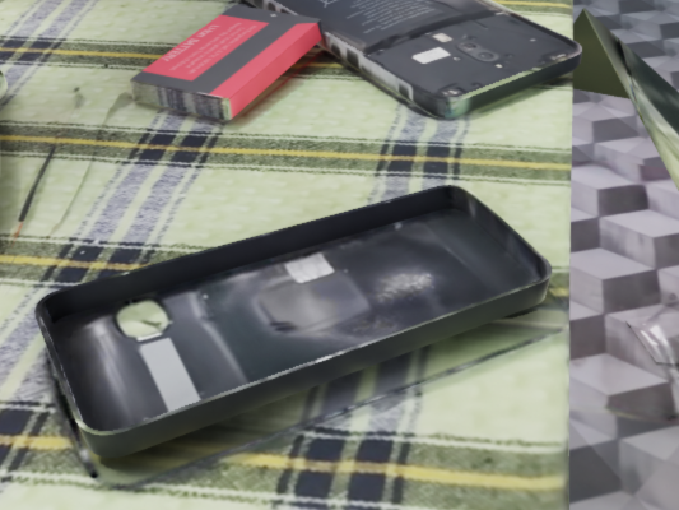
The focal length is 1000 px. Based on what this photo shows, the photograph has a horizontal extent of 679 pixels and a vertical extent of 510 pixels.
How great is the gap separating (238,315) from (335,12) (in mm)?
195

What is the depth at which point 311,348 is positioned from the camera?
0.25m

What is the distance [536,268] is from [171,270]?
9.7cm

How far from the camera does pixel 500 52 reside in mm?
382

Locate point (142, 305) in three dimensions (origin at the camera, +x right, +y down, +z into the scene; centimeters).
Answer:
(-5.2, 1.3, 26.5)

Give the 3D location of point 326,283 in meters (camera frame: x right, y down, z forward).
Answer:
(-0.003, 0.008, 0.273)

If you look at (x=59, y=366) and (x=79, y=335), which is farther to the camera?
(x=79, y=335)

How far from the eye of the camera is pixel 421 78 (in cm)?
36.7

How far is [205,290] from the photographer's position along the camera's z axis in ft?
0.89

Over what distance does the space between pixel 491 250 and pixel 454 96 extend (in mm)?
92

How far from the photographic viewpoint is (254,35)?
0.39 metres

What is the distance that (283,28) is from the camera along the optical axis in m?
0.39

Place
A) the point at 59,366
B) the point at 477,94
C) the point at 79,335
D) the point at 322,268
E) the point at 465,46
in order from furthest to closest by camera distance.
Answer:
the point at 465,46 → the point at 477,94 → the point at 322,268 → the point at 79,335 → the point at 59,366

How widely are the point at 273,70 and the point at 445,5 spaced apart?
0.295ft

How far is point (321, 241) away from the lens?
0.932 feet

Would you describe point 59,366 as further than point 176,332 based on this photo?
No

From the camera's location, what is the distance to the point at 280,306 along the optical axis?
0.27 metres

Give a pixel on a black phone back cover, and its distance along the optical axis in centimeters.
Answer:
(224, 316), 26.3 centimeters
